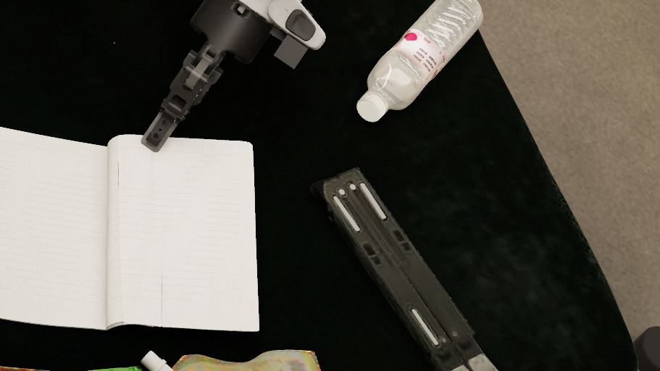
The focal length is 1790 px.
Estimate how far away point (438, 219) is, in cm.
197.5
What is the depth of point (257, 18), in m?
1.80
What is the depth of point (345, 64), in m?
2.04
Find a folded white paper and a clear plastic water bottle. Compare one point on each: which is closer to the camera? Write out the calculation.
Folded white paper: pixel (161, 223), depth ≈ 178.1 cm
Clear plastic water bottle: pixel (445, 26), depth ≈ 206.0 cm
Compare the depths: 178.1 < 206.0
Closer to the camera: folded white paper
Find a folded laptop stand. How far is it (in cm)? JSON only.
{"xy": [411, 301], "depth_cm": 187.8}
